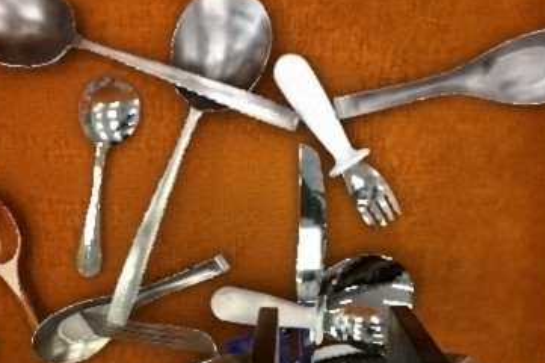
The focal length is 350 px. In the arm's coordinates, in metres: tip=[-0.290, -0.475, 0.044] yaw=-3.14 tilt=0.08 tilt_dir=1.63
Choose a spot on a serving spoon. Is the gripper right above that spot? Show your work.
Serving spoon: pixel (2, 0)
Where the gripper would land: (316, 234)
Offset right in the image ≈ -0.209 m
Offset up in the image ≈ 0.154 m
Image right, in the arm's axes = (cos(yaw), sin(yaw)) = (cos(-3.14), sin(-3.14)) = (-1.000, -0.002)
Image up, in the arm's axes = (-sin(yaw), cos(yaw)) = (0.002, -1.000)
Move = offset right × image right + offset up × image up = -0.209 × (-1.000, -0.002) + 0.154 × (0.002, -1.000) = (0.209, -0.154) m
Target = tip + move = (-0.290, -0.475) + (0.209, -0.154) = (-0.081, -0.629) m
Distance to move = √(0.209² + (-0.154)²) = 0.260 m
Lined up (within 0.02 m)? 0.260 ≥ 0.02, so no
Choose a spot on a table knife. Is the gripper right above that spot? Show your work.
Table knife: pixel (311, 265)
Where the gripper would land: (316, 234)
Offset right in the image ≈ -0.002 m
Offset up in the image ≈ -0.023 m
Image right, in the arm's axes = (cos(yaw), sin(yaw)) = (cos(-3.14), sin(-3.14)) = (-1.000, -0.002)
Image up, in the arm's axes = (-sin(yaw), cos(yaw)) = (0.002, -1.000)
Move = offset right × image right + offset up × image up = -0.002 × (-1.000, -0.002) + (-0.023) × (0.002, -1.000) = (0.002, 0.023) m
Target = tip + move = (-0.290, -0.475) + (0.002, 0.023) = (-0.288, -0.452) m
Distance to move = √(0.002² + 0.023²) = 0.023 m
Lined up (within 0.02 m)? 0.023 ≥ 0.02, so no
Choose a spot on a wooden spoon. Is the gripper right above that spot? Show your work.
Wooden spoon: pixel (3, 254)
Where the gripper would land: (316, 234)
Offset right in the image ≈ -0.226 m
Offset up in the image ≈ -0.019 m
Image right, in the arm's axes = (cos(yaw), sin(yaw)) = (cos(-3.14), sin(-3.14)) = (-1.000, -0.002)
Image up, in the arm's axes = (-sin(yaw), cos(yaw)) = (0.002, -1.000)
Move = offset right × image right + offset up × image up = -0.226 × (-1.000, -0.002) + (-0.019) × (0.002, -1.000) = (0.226, 0.019) m
Target = tip + move = (-0.290, -0.475) + (0.226, 0.019) = (-0.064, -0.456) m
Distance to move = √(0.226² + 0.019²) = 0.227 m
Lined up (within 0.02 m)? 0.227 ≥ 0.02, so no
